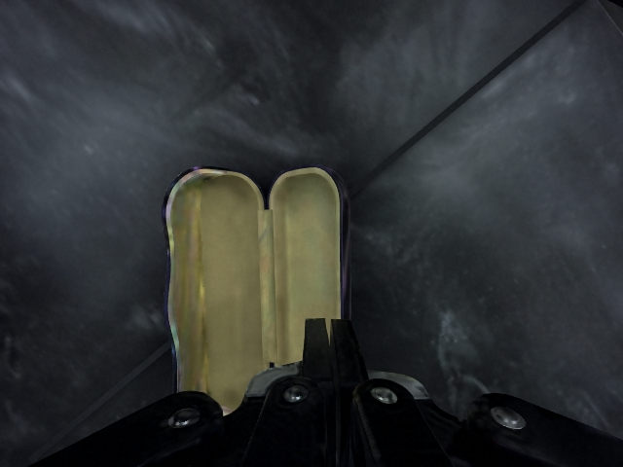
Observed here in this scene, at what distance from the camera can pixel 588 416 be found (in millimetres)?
221

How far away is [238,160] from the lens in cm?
20.8

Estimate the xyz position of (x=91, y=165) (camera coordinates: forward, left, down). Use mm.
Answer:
(209, 149, -46)

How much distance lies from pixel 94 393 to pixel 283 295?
155 millimetres

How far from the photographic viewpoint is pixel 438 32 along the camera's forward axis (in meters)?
0.200

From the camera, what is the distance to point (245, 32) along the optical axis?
0.201 metres

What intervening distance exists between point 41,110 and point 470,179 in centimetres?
29.0

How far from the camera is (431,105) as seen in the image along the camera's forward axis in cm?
20.4

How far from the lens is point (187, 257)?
0.180m

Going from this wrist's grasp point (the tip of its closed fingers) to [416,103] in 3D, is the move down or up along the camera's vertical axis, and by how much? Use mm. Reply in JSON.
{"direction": "up", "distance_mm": 124}

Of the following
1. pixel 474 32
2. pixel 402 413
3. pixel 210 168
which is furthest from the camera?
pixel 474 32

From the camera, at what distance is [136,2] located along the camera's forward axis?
20.0 centimetres

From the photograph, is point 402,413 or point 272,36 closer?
point 402,413

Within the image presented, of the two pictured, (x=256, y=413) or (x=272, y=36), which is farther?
(x=272, y=36)

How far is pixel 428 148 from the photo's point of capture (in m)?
0.206

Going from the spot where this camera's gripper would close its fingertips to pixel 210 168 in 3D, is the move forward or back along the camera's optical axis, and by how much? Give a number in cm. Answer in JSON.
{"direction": "forward", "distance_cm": 7.4}

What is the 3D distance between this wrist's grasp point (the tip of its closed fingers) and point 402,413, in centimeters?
5.2

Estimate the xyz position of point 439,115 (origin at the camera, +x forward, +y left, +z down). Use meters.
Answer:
(0.204, -0.084, -0.078)

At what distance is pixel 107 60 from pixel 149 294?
157mm

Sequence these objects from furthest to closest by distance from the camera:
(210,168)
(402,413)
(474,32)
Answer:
(474,32), (210,168), (402,413)

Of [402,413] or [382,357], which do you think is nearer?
[402,413]

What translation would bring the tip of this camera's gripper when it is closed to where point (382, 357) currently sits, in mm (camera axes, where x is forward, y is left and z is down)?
(116, -44, 49)

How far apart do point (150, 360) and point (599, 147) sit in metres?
0.339

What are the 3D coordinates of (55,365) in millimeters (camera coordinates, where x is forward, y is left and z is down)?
(221, 182, 94)

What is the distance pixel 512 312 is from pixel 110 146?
0.297 meters

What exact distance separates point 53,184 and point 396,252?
0.781 feet

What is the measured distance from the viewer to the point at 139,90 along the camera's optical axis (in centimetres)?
20.4
